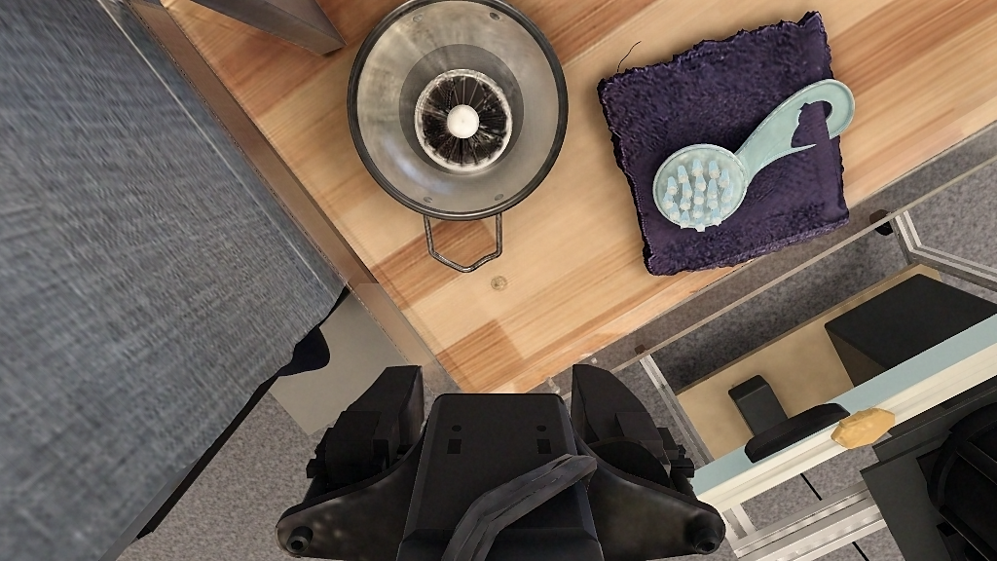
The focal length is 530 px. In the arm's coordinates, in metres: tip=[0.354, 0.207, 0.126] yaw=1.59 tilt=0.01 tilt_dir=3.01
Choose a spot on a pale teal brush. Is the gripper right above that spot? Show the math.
Pale teal brush: pixel (699, 181)
Where the gripper would land: (497, 287)
Error right in the picture ≈ 0.091 m
Error up in the picture ≈ 0.061 m
Picture right, in the arm's axes = (cos(yaw), sin(yaw)) = (cos(1.59), sin(1.59)) = (-0.019, 1.000)
Picture up, in the arm's axes = (-sin(yaw), cos(yaw)) = (-1.000, -0.019)
Move = error right × picture right + error up × picture up = 0.091 × (-0.019, 1.000) + 0.061 × (-1.000, -0.019) = (-0.063, 0.090) m
New position = tip + move = (0.354, 0.207) + (-0.063, 0.090) = (0.291, 0.297) m
Length of the move = √((-0.063)² + 0.090²) = 0.110 m
Lined up (within 0.02 m)? 0.110 ≥ 0.02, so no
